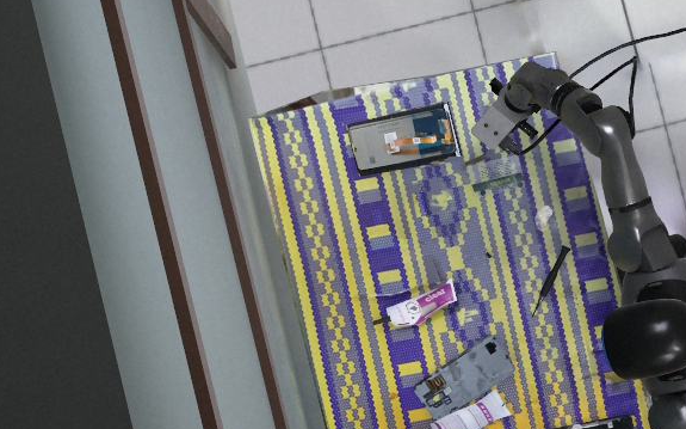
Operator: The phone display near <360, 124>: more than 28ft from the lens or not? (Y/N)
Robot: N
Operator: How far from the camera would you say the white glue tube near <456, 426> is (feet)?
Robot: About 14.0ft
Operator: how far away is the phone display near <360, 124> from the clear plastic packet near <505, 175>
Report lengths in feet.
Robot: About 0.8ft
Operator: Estimate the distance from the camera to pixel <635, 329>. Report lengths in feet.
Robot: About 12.3ft
